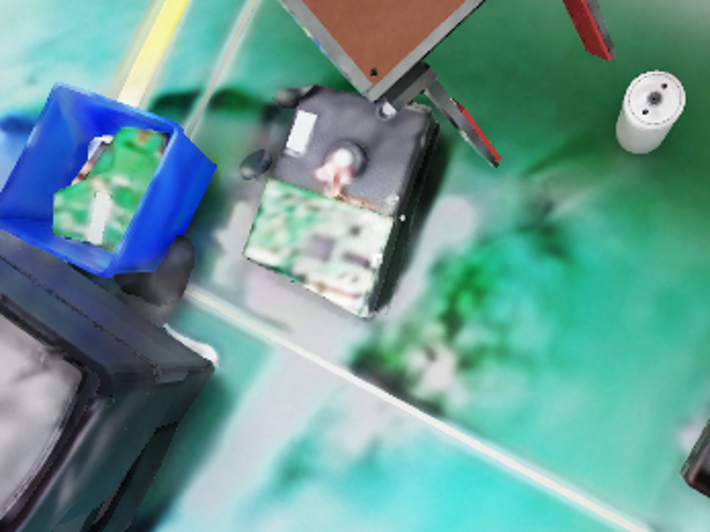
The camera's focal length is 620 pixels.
> If I'm looking through this camera, how far away is the cylinder @ 639,123, in cm? Roughly is fine. Leave out the unit.
34
> Depth of the blue plastic bin @ 68,129 from the viewer, in cm? Roughly is fine. Leave out the unit.
49
> how far the blue plastic bin @ 68,129 from the cylinder @ 639,123
Use cm. Roughly is fine. Leave out the unit.
40
> Estimate how far pixel 668,242 lies from pixel 385,483 in the physical scene. Use cm. Roughly is fine. Leave out the unit.
25
> Tell me which of pixel 84,471 and pixel 213,340 sits nearer to the lens.
pixel 84,471
> Is pixel 232,156 in excess of 91cm from the lens?
no
> what depth is pixel 397,215 at
Use cm. Roughly is fine. Leave out the unit.
42
